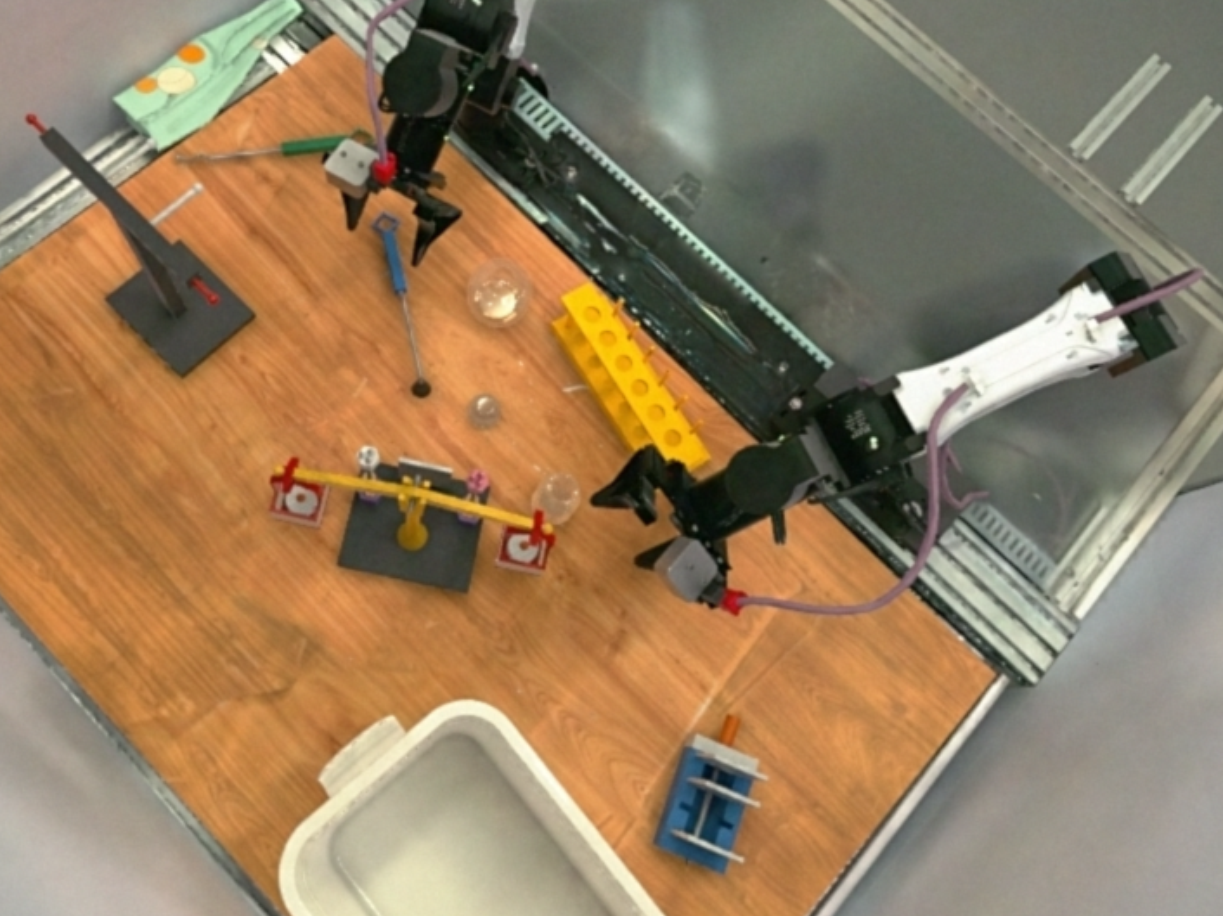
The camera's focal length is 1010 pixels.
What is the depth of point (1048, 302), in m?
1.279
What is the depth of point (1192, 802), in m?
0.769
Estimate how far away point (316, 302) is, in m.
1.183
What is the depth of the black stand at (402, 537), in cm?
108.6
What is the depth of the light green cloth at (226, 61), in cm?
130.1
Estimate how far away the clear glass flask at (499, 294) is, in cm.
117.3
